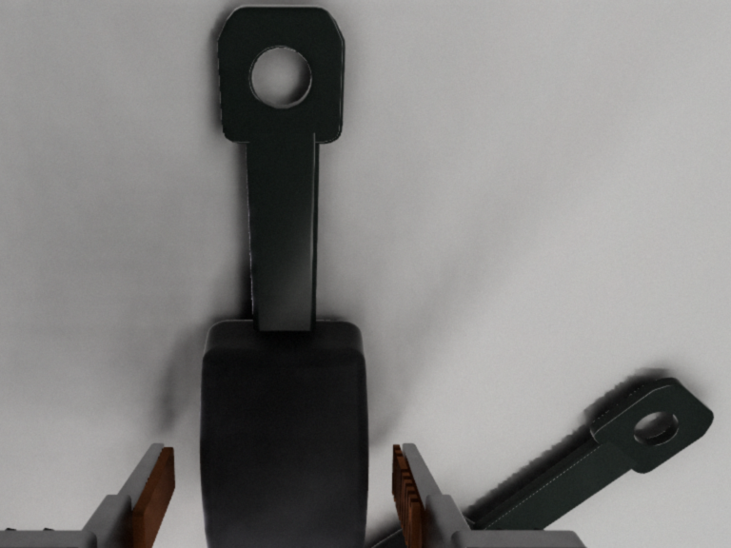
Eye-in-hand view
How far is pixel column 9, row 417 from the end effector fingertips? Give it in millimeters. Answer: 92 mm
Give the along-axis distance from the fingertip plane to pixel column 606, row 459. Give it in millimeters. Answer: 7 mm
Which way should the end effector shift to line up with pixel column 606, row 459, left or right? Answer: right
